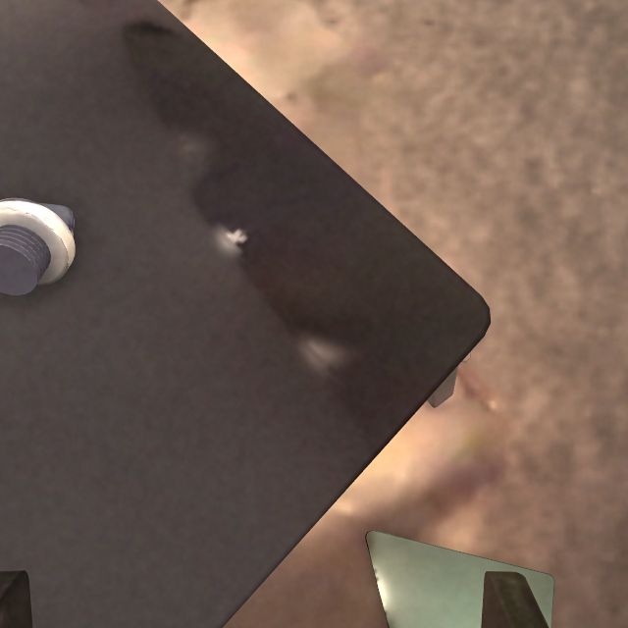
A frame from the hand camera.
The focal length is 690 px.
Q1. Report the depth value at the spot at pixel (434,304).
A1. 9.1 inches

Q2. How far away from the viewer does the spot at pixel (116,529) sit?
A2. 8.4 inches

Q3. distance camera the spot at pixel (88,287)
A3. 9.1 inches

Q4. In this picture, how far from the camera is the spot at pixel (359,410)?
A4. 8.8 inches

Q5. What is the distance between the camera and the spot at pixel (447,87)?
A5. 19.1 inches

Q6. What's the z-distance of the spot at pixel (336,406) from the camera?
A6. 8.8 inches

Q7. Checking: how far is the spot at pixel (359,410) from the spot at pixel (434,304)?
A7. 1.7 inches

